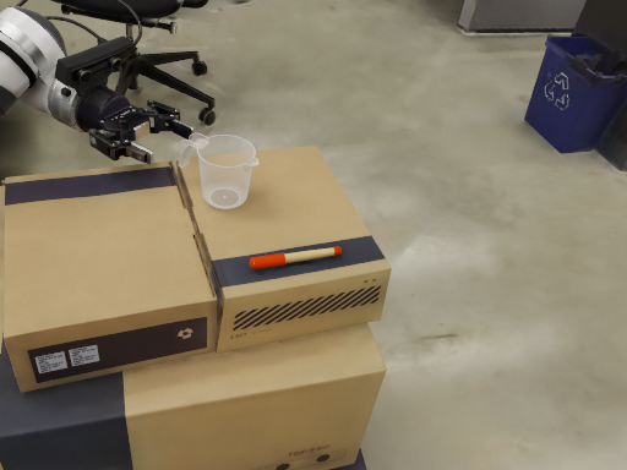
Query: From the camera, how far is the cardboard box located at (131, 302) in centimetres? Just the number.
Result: 73
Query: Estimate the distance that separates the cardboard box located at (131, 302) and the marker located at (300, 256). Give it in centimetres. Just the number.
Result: 23
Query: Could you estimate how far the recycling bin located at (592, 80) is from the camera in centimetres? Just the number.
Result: 234
